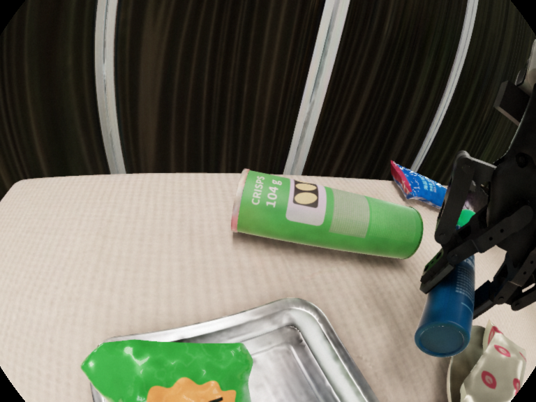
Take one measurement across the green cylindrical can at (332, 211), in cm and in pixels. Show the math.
Actual size ≈ 6.2 cm
Edges: (325, 248), (337, 189)
Apparent size = √((337 - 325)² + (248 - 189)²) = 60 px
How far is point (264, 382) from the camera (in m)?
0.12
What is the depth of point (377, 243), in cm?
20.2
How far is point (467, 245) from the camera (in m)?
0.10
